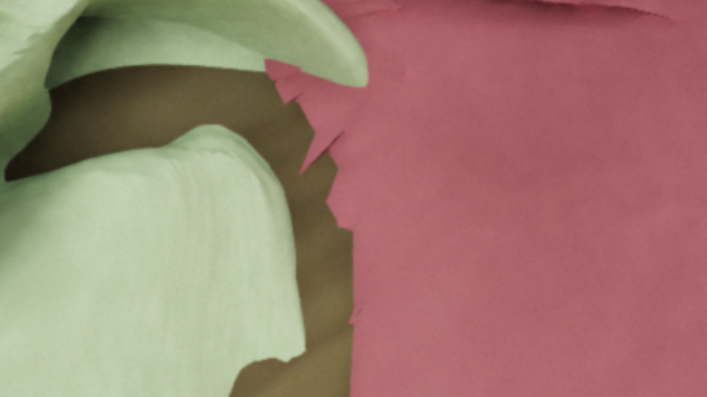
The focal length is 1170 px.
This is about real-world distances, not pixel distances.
range point x=656, y=61 to point x=580, y=36: 13 mm.
distance from camera to point x=179, y=330: 191 mm.
est. distance point x=239, y=179 to point x=179, y=330: 27 mm.
point x=239, y=179 z-depth: 196 mm.
